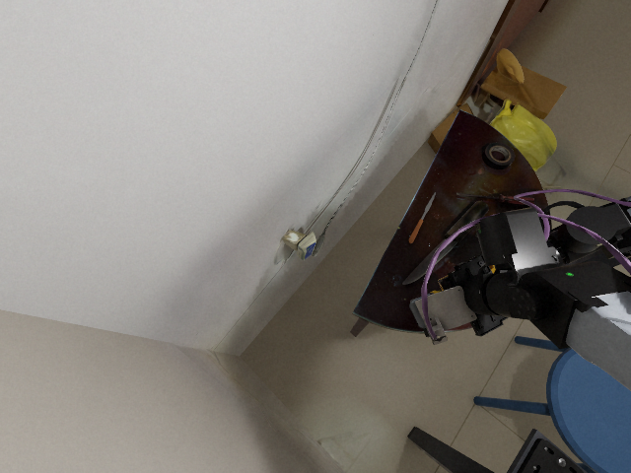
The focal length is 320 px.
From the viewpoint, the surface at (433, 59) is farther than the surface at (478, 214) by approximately 8 inches.
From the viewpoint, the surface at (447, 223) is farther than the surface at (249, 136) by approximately 9 inches.
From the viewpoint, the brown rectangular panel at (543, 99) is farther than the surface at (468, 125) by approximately 24 inches.
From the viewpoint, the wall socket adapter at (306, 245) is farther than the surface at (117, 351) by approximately 12 inches.
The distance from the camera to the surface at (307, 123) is 21 inches.
